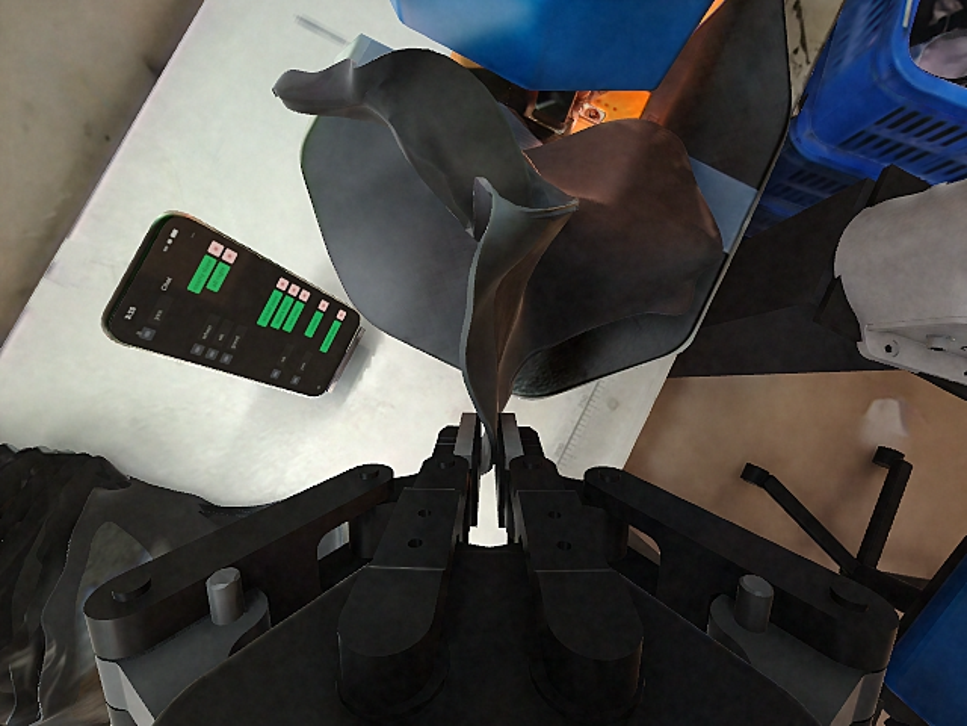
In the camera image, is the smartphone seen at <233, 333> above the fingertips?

Yes.

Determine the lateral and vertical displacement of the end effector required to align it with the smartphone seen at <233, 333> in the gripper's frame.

Move 16.6 cm to the left and 1.3 cm up to align with the smartphone seen at <233, 333>.

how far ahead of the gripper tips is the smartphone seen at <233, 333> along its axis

Approximately 14.5 cm.

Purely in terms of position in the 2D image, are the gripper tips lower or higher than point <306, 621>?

The gripper tips are higher in the 2D image.

